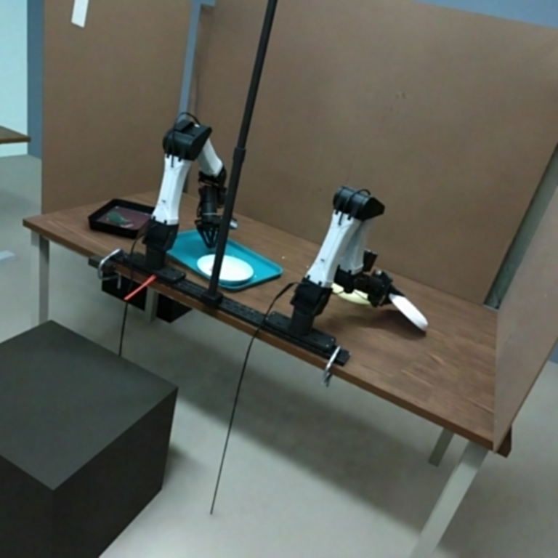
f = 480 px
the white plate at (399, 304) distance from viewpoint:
1.5 meters
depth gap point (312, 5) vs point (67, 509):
0.6 meters
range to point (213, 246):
1.6 meters
